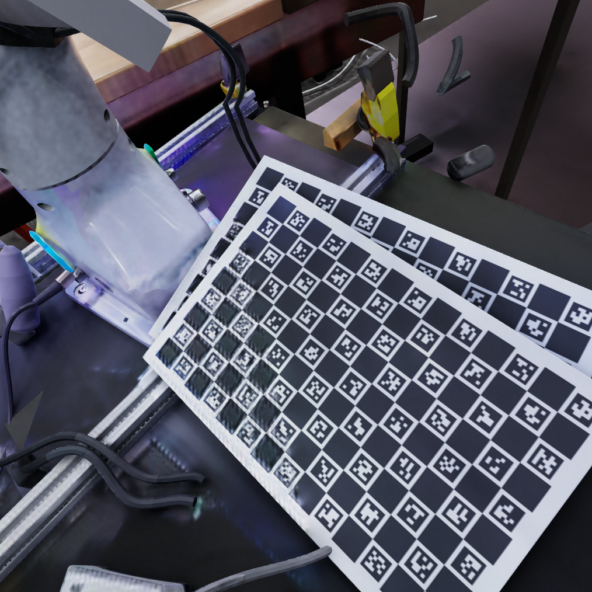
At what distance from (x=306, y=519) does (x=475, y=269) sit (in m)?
0.220

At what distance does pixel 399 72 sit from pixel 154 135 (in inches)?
45.39

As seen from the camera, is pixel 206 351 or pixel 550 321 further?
pixel 206 351

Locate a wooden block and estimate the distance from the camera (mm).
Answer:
[348,124], 473 mm

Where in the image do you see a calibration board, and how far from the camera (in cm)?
(320, 328), 33.5 cm

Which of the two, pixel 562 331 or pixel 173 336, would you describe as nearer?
pixel 562 331

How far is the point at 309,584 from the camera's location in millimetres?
299

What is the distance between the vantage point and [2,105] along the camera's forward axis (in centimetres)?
28.1

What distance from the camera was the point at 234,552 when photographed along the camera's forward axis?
31.6 cm

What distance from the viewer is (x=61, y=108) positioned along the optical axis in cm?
30.6

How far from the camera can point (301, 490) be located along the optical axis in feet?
1.011

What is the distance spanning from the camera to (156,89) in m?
0.584

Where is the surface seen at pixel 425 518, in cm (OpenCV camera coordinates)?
(8.4, 14.4, 28.4)

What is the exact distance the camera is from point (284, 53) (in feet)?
2.123

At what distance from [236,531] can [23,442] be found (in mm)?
221

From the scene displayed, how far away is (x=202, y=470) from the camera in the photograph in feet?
1.151

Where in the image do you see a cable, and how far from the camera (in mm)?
[105, 469], 332 mm

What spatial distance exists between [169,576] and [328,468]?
14.5 centimetres

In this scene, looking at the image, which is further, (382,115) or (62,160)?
(382,115)

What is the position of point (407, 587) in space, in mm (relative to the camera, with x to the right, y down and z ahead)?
(70, 185, 277)
